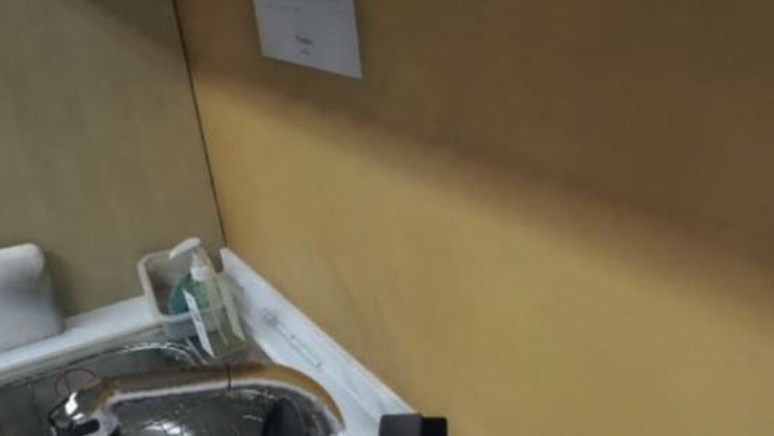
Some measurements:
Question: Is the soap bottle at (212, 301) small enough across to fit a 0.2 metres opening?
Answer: yes

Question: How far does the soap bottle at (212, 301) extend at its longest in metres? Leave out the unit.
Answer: 0.14

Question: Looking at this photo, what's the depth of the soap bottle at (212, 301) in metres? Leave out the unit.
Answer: 1.21

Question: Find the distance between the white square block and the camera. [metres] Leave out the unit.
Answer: 1.29

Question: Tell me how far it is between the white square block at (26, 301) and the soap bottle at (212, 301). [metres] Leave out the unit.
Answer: 0.36

